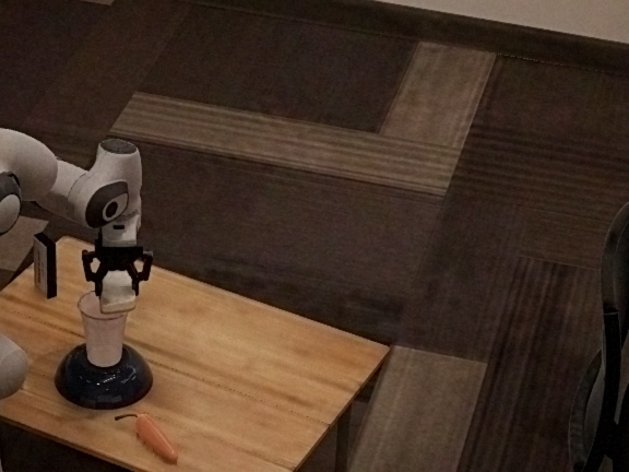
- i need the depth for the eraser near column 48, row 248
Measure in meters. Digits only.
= 4.22
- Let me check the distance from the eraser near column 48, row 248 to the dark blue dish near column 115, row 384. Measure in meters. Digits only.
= 0.39
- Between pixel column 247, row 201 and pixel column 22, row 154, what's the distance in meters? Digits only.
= 2.20
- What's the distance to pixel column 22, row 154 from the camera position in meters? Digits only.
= 3.42
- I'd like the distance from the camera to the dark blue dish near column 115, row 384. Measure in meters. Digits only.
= 3.99
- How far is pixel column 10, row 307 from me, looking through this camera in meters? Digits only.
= 4.26
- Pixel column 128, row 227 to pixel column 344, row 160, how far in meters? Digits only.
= 2.08
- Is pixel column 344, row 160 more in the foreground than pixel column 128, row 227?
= no
